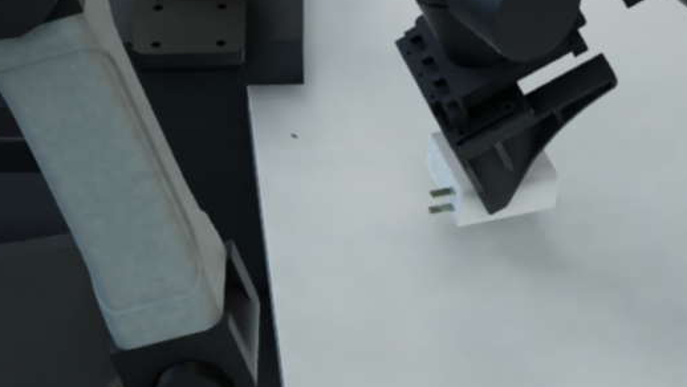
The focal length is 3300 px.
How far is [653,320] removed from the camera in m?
1.893

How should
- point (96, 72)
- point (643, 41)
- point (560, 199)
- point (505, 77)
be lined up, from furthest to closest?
point (643, 41), point (560, 199), point (505, 77), point (96, 72)

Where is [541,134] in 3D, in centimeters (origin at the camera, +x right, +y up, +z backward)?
(11.3, 3.4, -187.9)

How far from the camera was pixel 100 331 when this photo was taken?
2.154m

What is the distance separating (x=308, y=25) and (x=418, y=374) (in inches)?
13.78

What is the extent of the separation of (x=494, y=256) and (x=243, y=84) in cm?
23.1

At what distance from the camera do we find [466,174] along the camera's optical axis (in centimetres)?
186.4

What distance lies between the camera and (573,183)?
6.545ft

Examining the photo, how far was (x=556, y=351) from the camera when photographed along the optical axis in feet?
6.142

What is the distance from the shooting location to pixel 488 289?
75.47 inches

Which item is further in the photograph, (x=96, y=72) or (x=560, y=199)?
(x=560, y=199)

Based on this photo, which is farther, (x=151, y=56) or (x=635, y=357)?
(x=151, y=56)

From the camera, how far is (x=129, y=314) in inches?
62.83

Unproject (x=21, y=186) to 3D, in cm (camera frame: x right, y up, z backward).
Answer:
(-31.5, 0.7, -323.2)

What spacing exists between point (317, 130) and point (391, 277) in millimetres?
151

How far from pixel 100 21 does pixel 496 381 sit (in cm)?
43.0

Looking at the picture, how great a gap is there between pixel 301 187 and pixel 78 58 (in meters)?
0.503

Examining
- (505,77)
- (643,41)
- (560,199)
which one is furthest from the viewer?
(643,41)

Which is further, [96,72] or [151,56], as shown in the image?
[151,56]

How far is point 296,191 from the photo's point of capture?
1.994 metres

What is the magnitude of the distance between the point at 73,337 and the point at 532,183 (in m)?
0.382

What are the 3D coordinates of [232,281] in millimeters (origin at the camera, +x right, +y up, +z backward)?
(-55, -44, -1646)

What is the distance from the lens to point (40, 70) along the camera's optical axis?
151.0 centimetres
